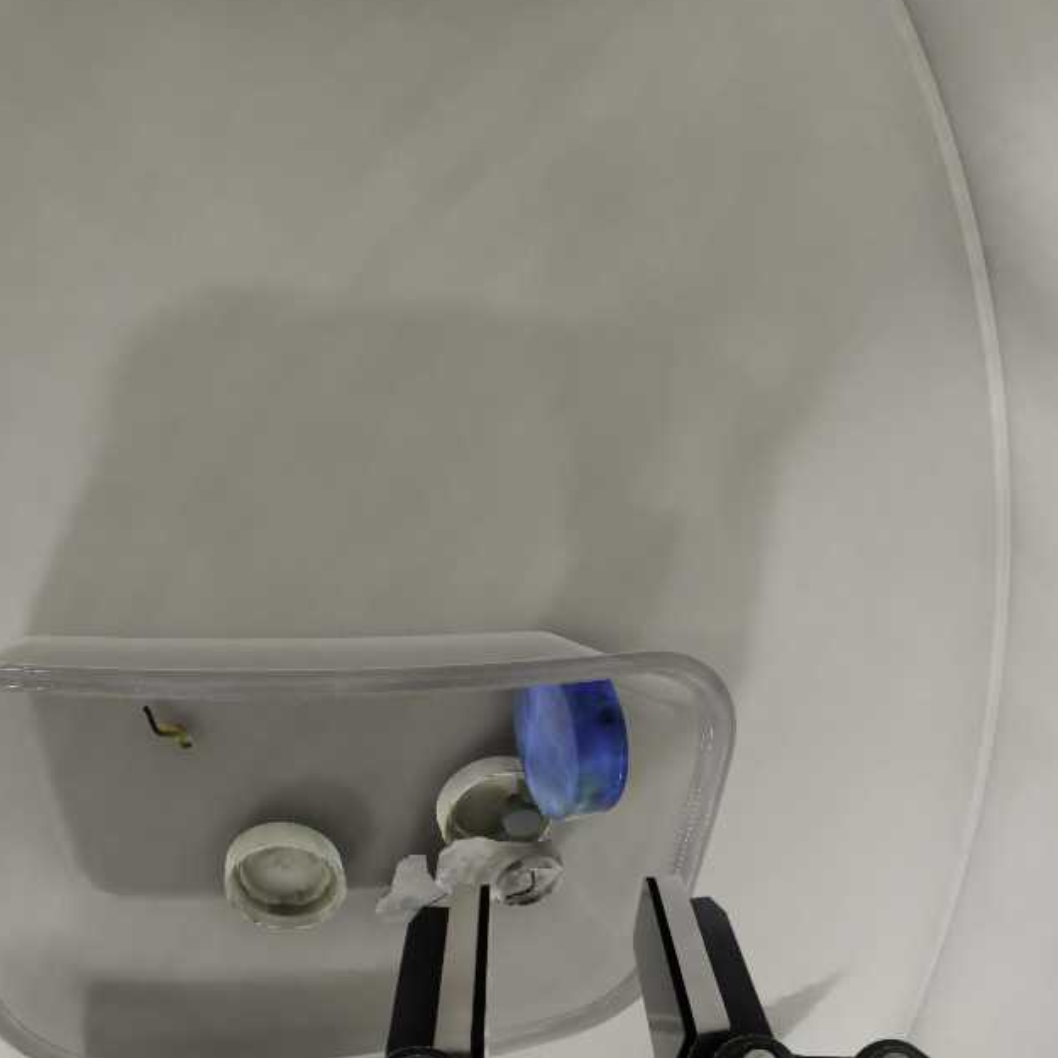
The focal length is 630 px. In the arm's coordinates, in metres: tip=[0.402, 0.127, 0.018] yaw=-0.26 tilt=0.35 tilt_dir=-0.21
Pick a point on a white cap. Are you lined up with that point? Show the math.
White cap: pixel (285, 862)
Where the gripper would land: (468, 746)
Error right in the picture ~ -0.052 m
Error up in the picture ~ -0.028 m
Picture right, in the arm's axes = (cos(yaw), sin(yaw)) = (cos(-0.26), sin(-0.26)) = (0.966, -0.257)
Picture up, in the arm's axes = (-sin(yaw), cos(yaw)) = (0.257, 0.966)
Move = error right * picture right + error up * picture up = -0.052 * (0.966, -0.257) + (-0.028) * (0.257, 0.966) = (-0.057, -0.014) m
Goal = tip + move = (0.402, 0.127) + (-0.057, -0.014) = (0.345, 0.113) m
Length of the move = sqrt((-0.057)**2 + (-0.014)**2) = 0.059 m
Lined up (within 0.02 m)? 0.059 >= 0.02, so no
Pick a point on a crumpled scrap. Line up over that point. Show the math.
Crumpled scrap: pixel (508, 870)
Where the gripper would land: (468, 746)
Error right in the picture ~ 0.007 m
Error up in the picture ~ -0.037 m
Picture right, in the arm's axes = (cos(yaw), sin(yaw)) = (cos(-0.26), sin(-0.26)) = (0.966, -0.257)
Picture up, in the arm's axes = (-sin(yaw), cos(yaw)) = (0.257, 0.966)
Move = error right * picture right + error up * picture up = 0.007 * (0.966, -0.257) + (-0.037) * (0.257, 0.966) = (-0.003, -0.038) m
Goal = tip + move = (0.402, 0.127) + (-0.003, -0.038) = (0.399, 0.089) m
Length of the move = sqrt((-0.003)**2 + (-0.038)**2) = 0.038 m
Lined up to begin with (within 0.02 m)? 0.038 >= 0.02, so no
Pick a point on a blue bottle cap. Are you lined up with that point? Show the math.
Blue bottle cap: pixel (567, 737)
Where the gripper would land: (468, 746)
Error right in the picture ~ 0.012 m
Error up in the picture ~ 0.020 m
Picture right, in the arm's axes = (cos(yaw), sin(yaw)) = (cos(-0.26), sin(-0.26)) = (0.966, -0.257)
Picture up, in the arm's axes = (-sin(yaw), cos(yaw)) = (0.257, 0.966)
Move = error right * picture right + error up * picture up = 0.012 * (0.966, -0.257) + 0.020 * (0.257, 0.966) = (0.017, 0.016) m
Goal = tip + move = (0.402, 0.127) + (0.017, 0.016) = (0.419, 0.143) m
Length of the move = sqrt(0.017**2 + 0.016**2) = 0.023 m
Lined up (within 0.02 m)? 0.023 >= 0.02, so no
